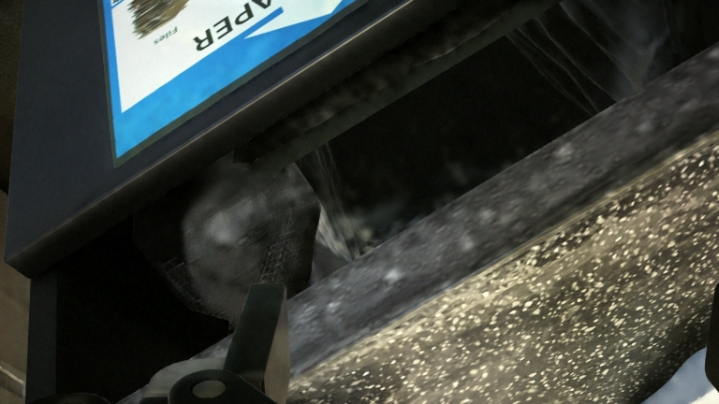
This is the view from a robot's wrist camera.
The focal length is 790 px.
**Please tell me the depth of the spot at (520, 209) as seen from the camera.**
265 mm

**Roughly how far is the spot at (520, 209) from the spot at (431, 277) in the actual scene?**
37 mm

**Estimate the distance that separates the spot at (569, 126) and the spot at (194, 346).**
470 mm

**What is the distance between the camera and the spot at (431, 277)?**
266 mm

**Depth of the spot at (346, 256) from the viewer?**
744 mm

**Which has the larger depth value, the spot at (432, 29) or the spot at (533, 275)?**
the spot at (432, 29)

